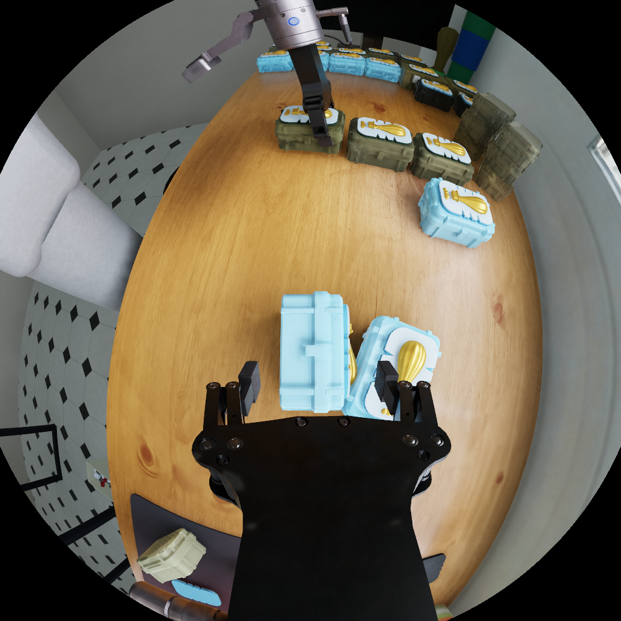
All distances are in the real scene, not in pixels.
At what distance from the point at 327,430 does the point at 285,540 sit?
4.3cm

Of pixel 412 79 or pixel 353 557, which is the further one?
pixel 412 79

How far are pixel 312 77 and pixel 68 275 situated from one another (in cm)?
41.9

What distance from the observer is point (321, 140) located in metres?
0.259

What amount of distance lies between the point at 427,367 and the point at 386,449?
136mm

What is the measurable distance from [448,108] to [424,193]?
39.9cm

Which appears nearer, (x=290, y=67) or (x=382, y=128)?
(x=382, y=128)

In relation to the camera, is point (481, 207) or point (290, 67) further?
point (290, 67)

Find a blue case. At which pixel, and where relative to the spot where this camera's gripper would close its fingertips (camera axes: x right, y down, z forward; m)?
(326, 379), offset (0.007, 0.012, 0.033)

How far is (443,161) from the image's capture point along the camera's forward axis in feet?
0.802

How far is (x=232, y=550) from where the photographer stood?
0.562 ft

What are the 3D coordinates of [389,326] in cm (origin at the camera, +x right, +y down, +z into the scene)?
(6.7, 1.4, 19.1)

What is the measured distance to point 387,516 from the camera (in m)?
0.041

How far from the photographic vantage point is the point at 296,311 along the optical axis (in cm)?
17.7

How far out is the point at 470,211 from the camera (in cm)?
21.6

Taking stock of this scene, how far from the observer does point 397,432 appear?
0.072 meters

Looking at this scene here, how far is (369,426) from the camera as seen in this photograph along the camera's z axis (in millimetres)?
76

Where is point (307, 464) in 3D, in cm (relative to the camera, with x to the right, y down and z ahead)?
(-0.1, 4.7, 6.1)
